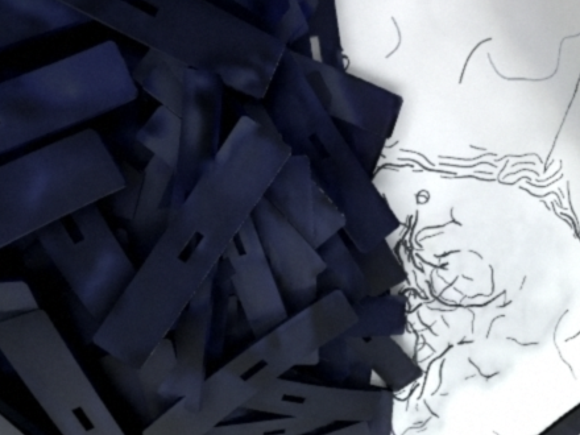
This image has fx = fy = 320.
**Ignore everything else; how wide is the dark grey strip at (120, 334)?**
About 2 centimeters.

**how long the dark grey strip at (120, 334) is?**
I'd put the dark grey strip at (120, 334) at 10 centimeters.

